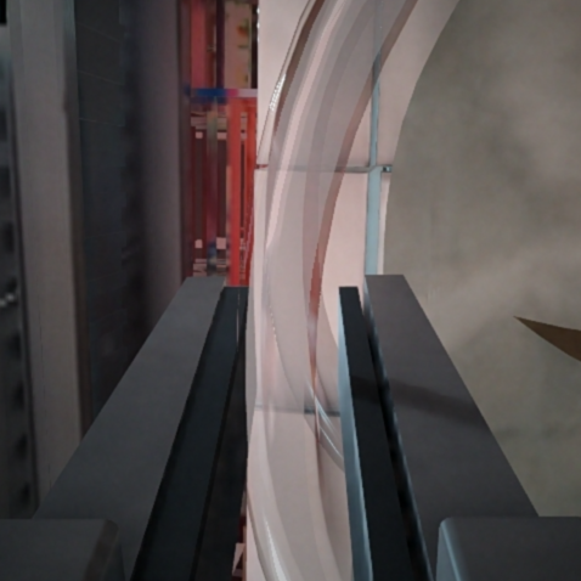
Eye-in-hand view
For the surface at 268,84 versus the surface at 447,297, the deeper object is the surface at 268,84.
The depth at the surface at 491,370 is 0.107 m.
The surface at 551,485 has a depth from the camera of 0.108 m.
distance from the surface at 551,485 to the surface at 395,161 is roughly 0.056 m
The camera's distance to the surface at 526,3 comes out to 0.089 m.
The picture puts the surface at 395,161 at a depth of 0.085 m.
